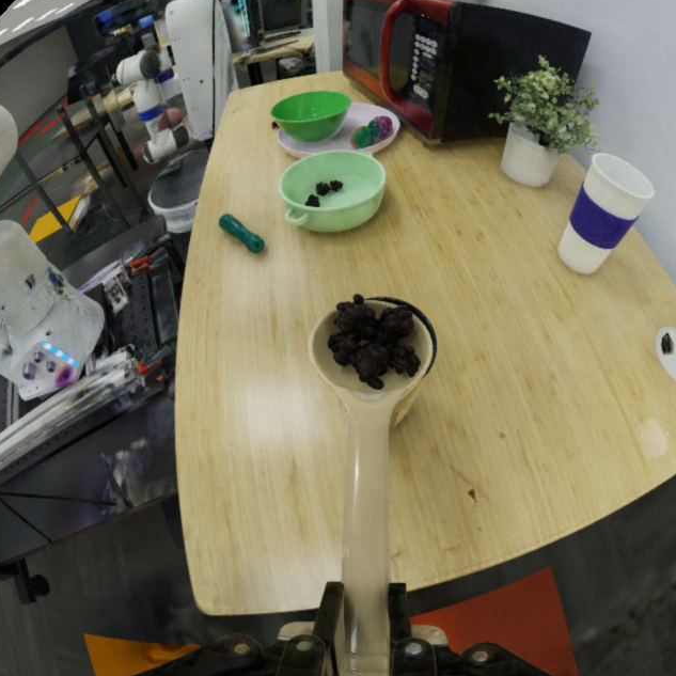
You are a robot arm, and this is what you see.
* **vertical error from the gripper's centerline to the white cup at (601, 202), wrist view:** up 0.290 m
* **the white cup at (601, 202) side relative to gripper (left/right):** right
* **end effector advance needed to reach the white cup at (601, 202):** 0.201 m
